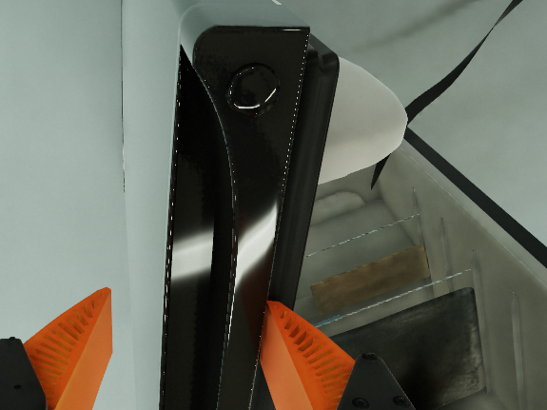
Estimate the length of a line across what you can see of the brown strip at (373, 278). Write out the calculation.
Physical span ~ 18.6 cm
Edge pixels: (315, 299), (426, 259)
Span in pixels = sqrt((426 - 315)**2 + (299 - 259)**2) = 118 px
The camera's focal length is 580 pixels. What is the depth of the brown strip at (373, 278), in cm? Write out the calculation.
Depth = focal length * physical span / span in pixels = 580 * 18.6 / 118 = 91.4 cm
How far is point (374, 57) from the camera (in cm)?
100.5
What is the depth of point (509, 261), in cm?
64.3
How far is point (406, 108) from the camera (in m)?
0.899
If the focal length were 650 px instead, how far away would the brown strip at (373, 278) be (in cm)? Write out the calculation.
Depth = focal length * physical span / span in pixels = 650 * 18.6 / 118 = 102.5 cm
